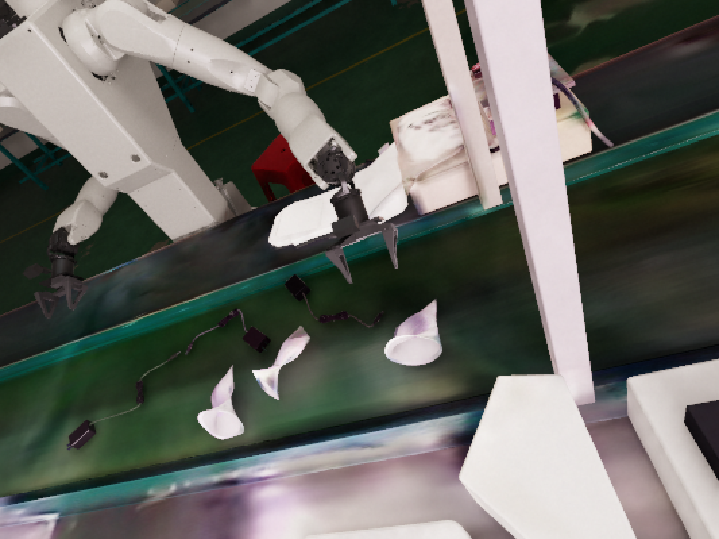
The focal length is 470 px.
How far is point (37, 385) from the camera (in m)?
1.414
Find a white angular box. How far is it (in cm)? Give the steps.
Pixel: (541, 430)
Edge pixels: (475, 499), (593, 445)
Apparent size = √((593 − 475)² + (499 − 445)²) = 130 px
Actual size ≈ 15.3 cm
Depth = focal length × actual size / apparent size = 470 × 15.3 / 130 = 55.3 cm
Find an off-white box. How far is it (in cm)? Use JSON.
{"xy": [453, 174], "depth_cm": 98.4}
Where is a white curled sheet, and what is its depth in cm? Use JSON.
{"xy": [428, 347], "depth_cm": 82.1}
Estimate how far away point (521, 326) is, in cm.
80.0
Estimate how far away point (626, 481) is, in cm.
59.5
